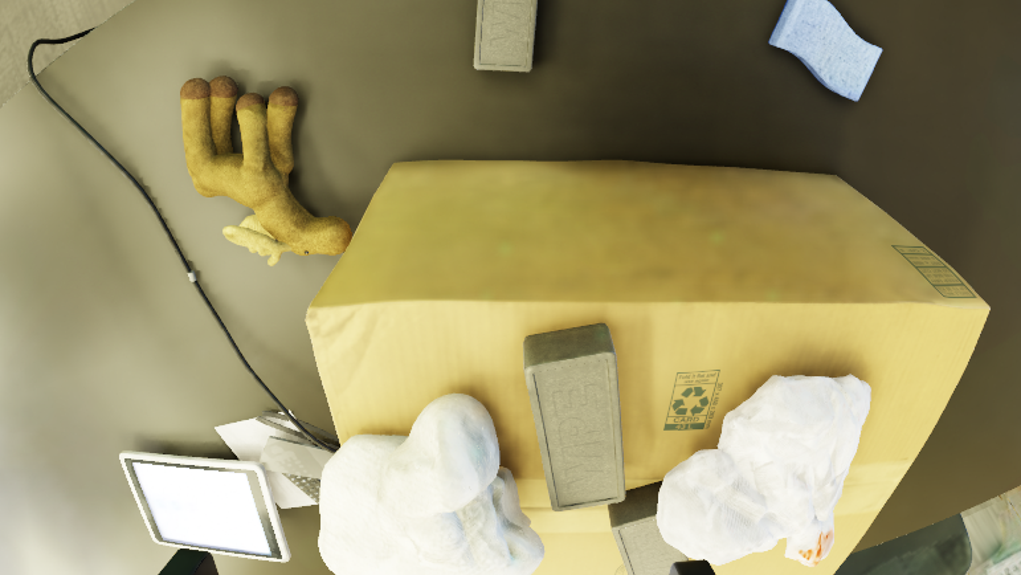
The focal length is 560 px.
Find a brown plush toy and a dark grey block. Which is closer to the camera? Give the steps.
Brown plush toy: pixel (205, 154), depth ≈ 46.9 cm
Dark grey block: pixel (567, 371), depth ≈ 29.2 cm
Depths: 29.2 < 46.9
Answer: dark grey block
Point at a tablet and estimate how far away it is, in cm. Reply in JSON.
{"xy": [203, 508], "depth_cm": 77.0}
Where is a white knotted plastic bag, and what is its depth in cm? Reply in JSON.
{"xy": [791, 456], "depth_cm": 29.3}
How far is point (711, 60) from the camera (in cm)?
44.6
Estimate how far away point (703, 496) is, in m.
0.31
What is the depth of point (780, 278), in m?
0.32
